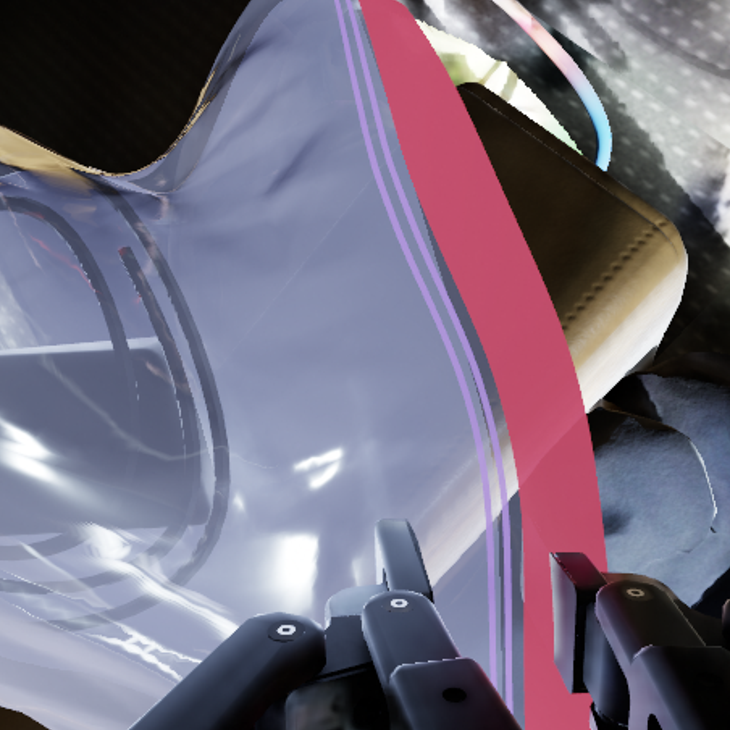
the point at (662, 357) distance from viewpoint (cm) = 88.2
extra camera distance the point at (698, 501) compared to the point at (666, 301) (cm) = 4.8
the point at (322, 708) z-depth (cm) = 10.9
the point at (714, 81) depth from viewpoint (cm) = 89.7
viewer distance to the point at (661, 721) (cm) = 9.0
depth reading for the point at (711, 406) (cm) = 36.1
